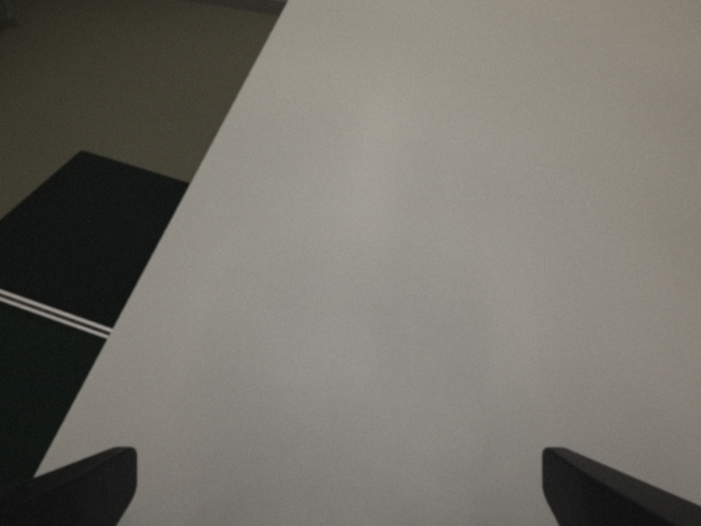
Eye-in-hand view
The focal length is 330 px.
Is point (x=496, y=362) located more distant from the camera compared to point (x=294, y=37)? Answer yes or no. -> no
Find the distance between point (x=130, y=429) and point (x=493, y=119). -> 44.3 centimetres
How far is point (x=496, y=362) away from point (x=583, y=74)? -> 46.1 centimetres
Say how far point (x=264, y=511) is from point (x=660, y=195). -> 45.6 centimetres
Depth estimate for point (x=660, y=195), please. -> 34.3 centimetres
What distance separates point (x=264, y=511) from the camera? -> 19.1 centimetres
